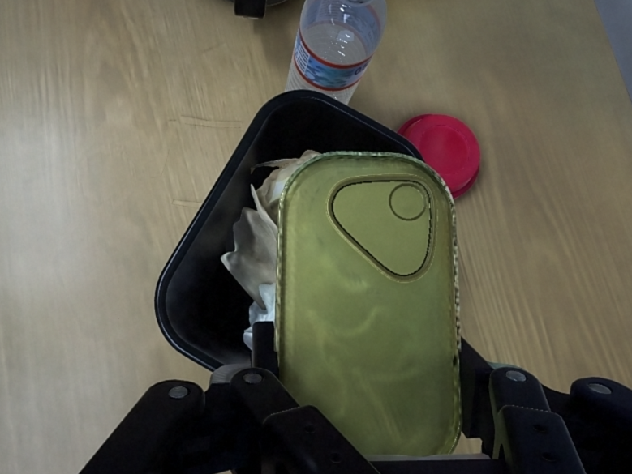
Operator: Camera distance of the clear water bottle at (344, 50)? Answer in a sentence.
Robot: I'd say 0.331 meters.
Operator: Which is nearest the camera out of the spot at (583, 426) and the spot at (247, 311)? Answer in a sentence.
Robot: That would be the spot at (583, 426).
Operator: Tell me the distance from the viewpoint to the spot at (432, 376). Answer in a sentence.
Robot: The spot at (432, 376) sits about 0.143 meters away.
